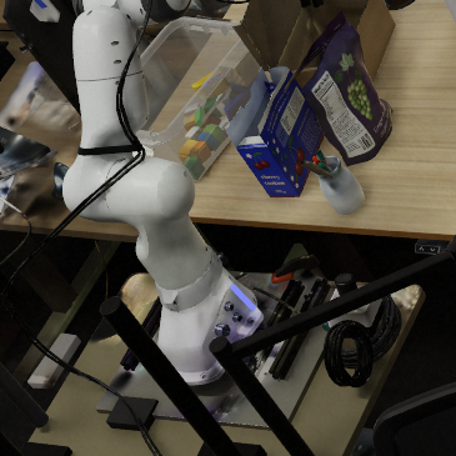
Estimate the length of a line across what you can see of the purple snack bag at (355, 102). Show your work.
Physical size ~ 22.9 cm
Edge pixels: (309, 47), (387, 139)
Size in pixels = sqrt((387 - 309)**2 + (139 - 47)**2) = 121 px
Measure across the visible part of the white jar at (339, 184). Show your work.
Physical size ~ 6.4 cm
Edge pixels: (323, 195), (353, 175)
Size in pixels = sqrt((353 - 323)**2 + (195 - 175)**2) = 36 px
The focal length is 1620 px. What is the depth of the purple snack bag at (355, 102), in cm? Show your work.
Depth = focal length * physical size / size in pixels = 1620 * 22.9 / 121 = 306.6 cm
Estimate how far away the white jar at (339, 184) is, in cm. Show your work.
Depth = focal length * physical size / size in pixels = 1620 * 6.4 / 36 = 288.0 cm
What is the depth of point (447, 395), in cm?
231.3
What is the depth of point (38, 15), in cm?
332.7
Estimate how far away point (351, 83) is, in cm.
295.5
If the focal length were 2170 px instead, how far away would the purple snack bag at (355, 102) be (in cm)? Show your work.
Depth = focal length * physical size / size in pixels = 2170 * 22.9 / 121 = 410.7 cm
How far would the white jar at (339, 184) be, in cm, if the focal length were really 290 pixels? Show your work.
Depth = focal length * physical size / size in pixels = 290 * 6.4 / 36 = 51.6 cm
